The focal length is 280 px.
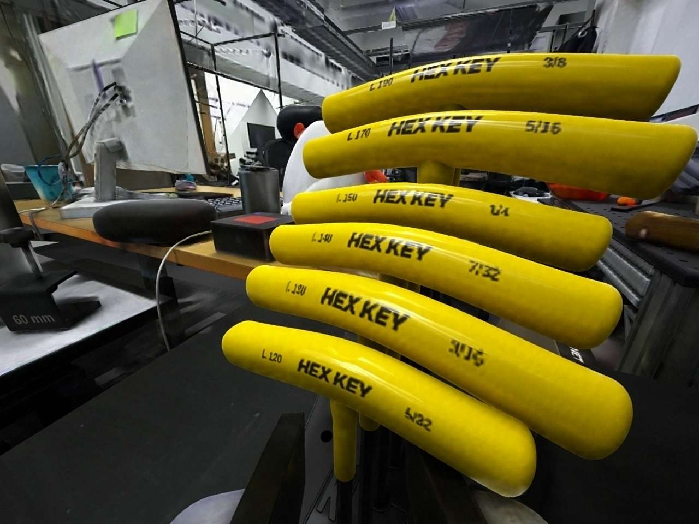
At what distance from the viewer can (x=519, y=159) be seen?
8.6 cm

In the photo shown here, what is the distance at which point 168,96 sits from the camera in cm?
69.4

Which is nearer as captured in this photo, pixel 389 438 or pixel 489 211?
pixel 489 211

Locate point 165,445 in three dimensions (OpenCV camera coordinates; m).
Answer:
(-0.119, 0.119, 0.183)

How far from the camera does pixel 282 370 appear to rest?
70 mm

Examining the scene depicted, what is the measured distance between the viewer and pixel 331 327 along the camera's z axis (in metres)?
0.311

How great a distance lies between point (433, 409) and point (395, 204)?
0.199ft

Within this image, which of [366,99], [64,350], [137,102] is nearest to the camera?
[366,99]

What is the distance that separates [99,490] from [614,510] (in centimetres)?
28.2

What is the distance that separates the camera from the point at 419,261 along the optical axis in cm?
7.5

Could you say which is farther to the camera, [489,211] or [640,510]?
[640,510]

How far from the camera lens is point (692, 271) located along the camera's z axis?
0.250 meters

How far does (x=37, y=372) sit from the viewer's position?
1.268 feet

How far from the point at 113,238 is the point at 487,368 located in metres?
0.622

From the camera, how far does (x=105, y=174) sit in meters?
0.813

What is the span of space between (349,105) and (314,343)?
0.115 m

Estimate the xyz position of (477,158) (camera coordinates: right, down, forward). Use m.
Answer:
(0.042, -0.034, 0.093)
